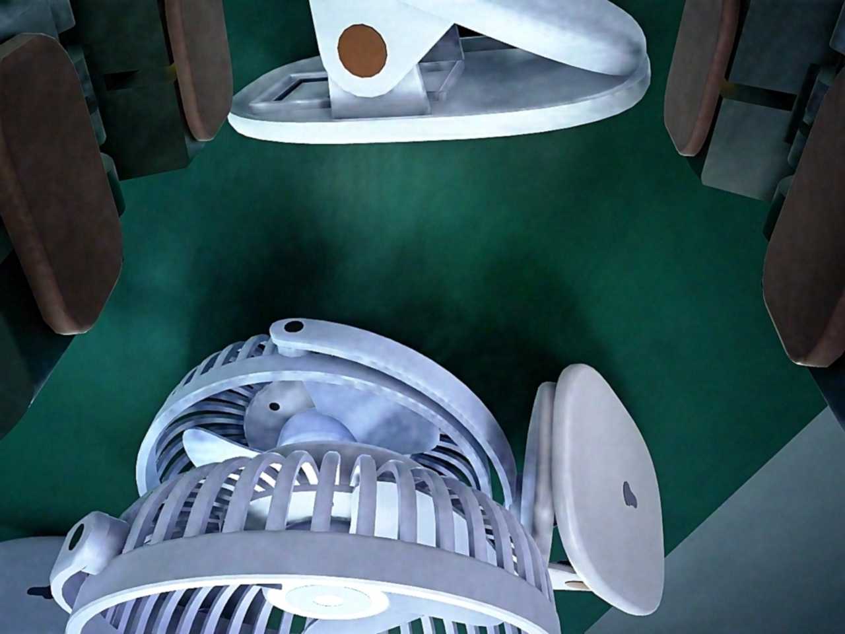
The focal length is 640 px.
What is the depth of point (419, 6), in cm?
13.4
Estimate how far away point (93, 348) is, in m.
0.282
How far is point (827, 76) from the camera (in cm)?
9.0
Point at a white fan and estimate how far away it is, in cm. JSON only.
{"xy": [343, 395], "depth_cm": 25.6}
